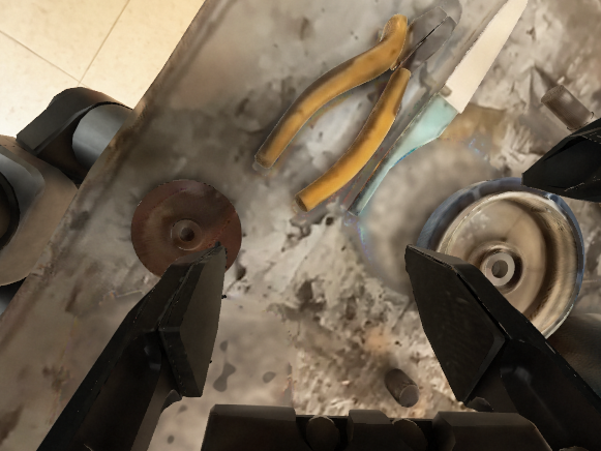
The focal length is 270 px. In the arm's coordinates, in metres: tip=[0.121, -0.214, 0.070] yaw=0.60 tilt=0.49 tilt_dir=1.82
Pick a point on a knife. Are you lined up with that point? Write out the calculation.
Knife: pixel (458, 99)
Spot straight below the gripper: (288, 236)
Offset right in the picture ≈ 0.105 m
Offset up in the picture ≈ 0.084 m
Picture right, in the arm's axes = (cos(yaw), sin(yaw)) = (cos(0.60), sin(0.60)) = (0.825, 0.565)
Picture up, in the arm's axes = (-sin(yaw), cos(yaw)) = (-0.565, 0.825)
Move = offset right × picture right + offset up × picture up = 0.105 × (0.825, 0.565) + 0.084 × (-0.565, 0.825) = (0.039, 0.129) m
New position = tip + move = (0.121, -0.214) + (0.039, 0.129) = (0.160, -0.085) m
Length of the move = √(0.039² + 0.129²) = 0.135 m
Lined up (within 0.02 m)? 0.135 ≥ 0.02, so no
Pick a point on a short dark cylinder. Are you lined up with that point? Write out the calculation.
Short dark cylinder: pixel (397, 388)
Spot straight below the gripper: (288, 236)
Offset right in the picture ≈ 0.068 m
Offset up in the picture ≈ -0.095 m
Picture right, in the arm's axes = (cos(yaw), sin(yaw)) = (cos(0.60), sin(0.60)) = (0.825, 0.565)
Picture up, in the arm's axes = (-sin(yaw), cos(yaw)) = (-0.565, 0.825)
Move = offset right × picture right + offset up × picture up = 0.068 × (0.825, 0.565) + (-0.095) × (-0.565, 0.825) = (0.110, -0.040) m
New position = tip + move = (0.121, -0.214) + (0.110, -0.040) = (0.231, -0.254) m
Length of the move = √(0.110² + (-0.040)²) = 0.117 m
Lined up (within 0.02 m)? 0.117 ≥ 0.02, so no
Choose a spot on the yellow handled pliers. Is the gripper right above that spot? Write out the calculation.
Yellow handled pliers: pixel (391, 42)
Spot straight below the gripper: (288, 236)
Offset right in the picture ≈ 0.053 m
Offset up in the picture ≈ 0.106 m
Picture right, in the arm's axes = (cos(yaw), sin(yaw)) = (cos(0.60), sin(0.60)) = (0.825, 0.565)
Picture up, in the arm's axes = (-sin(yaw), cos(yaw)) = (-0.565, 0.825)
Move = offset right × picture right + offset up × picture up = 0.053 × (0.825, 0.565) + 0.106 × (-0.565, 0.825) = (-0.016, 0.117) m
New position = tip + move = (0.121, -0.214) + (-0.016, 0.117) = (0.105, -0.097) m
Length of the move = √((-0.016)² + 0.117²) = 0.118 m
Lined up (within 0.02 m)? 0.118 ≥ 0.02, so no
